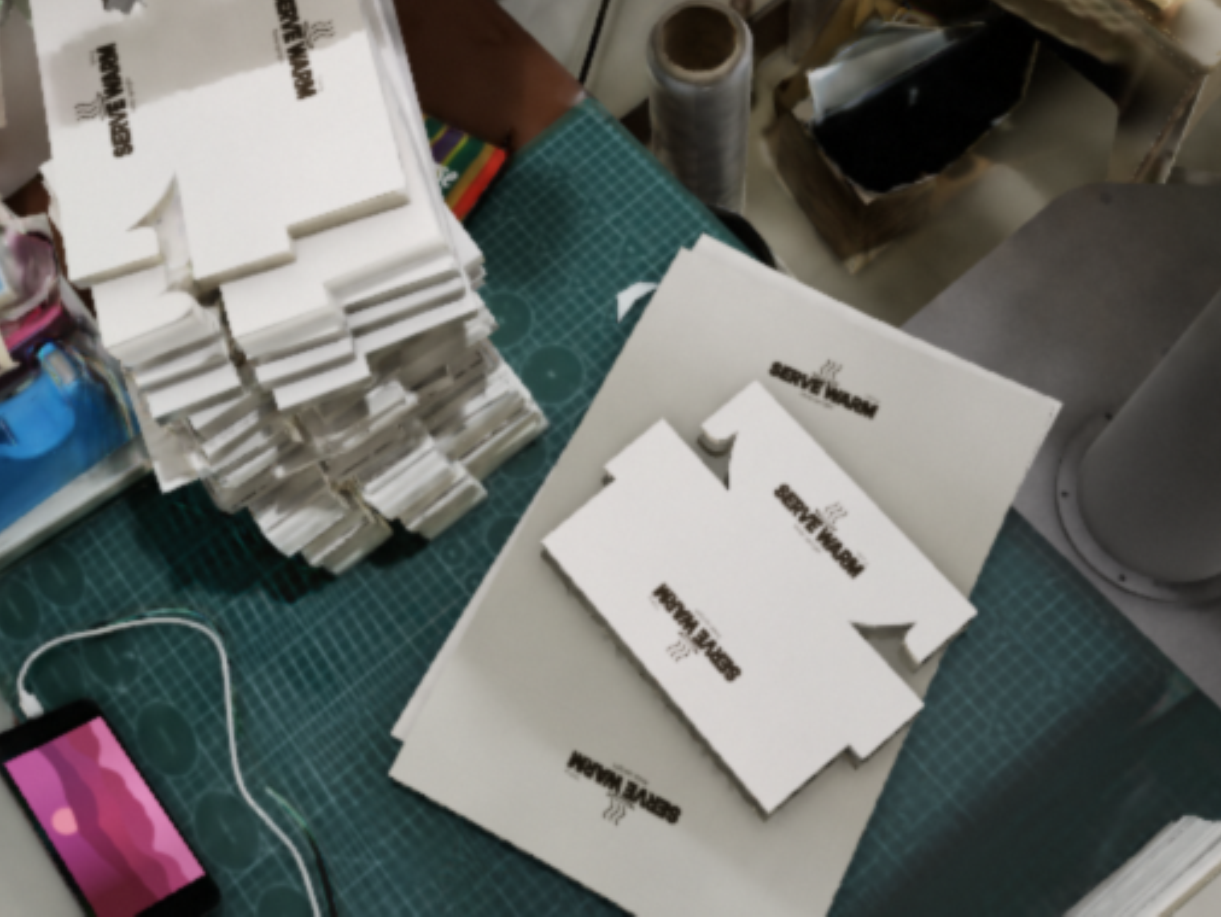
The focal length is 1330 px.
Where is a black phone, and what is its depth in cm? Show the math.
Pixel: (114, 804)
Edge pixels: (48, 857), (154, 791)
Apparent size = sqrt((154 - 48)^2 + (857 - 791)^2) = 125 px
Physical size: about 7.7 cm
Distance from the camera = focal length * physical size / apparent size = 1330 * 7.7 / 125 = 81.9 cm
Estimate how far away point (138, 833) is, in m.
0.85
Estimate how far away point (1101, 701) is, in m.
0.82
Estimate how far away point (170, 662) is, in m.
0.91
